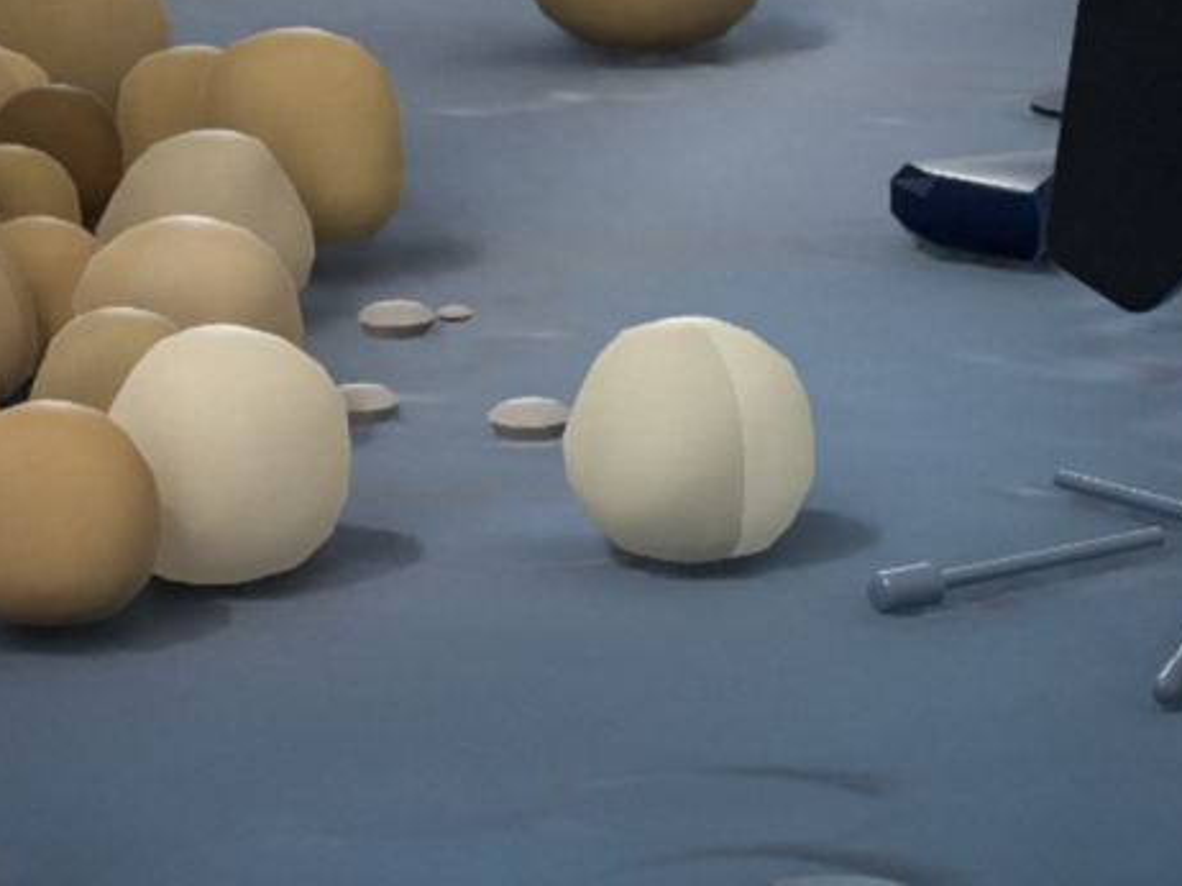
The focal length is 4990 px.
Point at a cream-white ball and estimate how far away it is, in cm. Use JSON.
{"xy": [702, 436], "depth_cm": 61.6}
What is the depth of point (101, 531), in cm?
59.3
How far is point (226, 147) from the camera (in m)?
0.76
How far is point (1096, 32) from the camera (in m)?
0.41
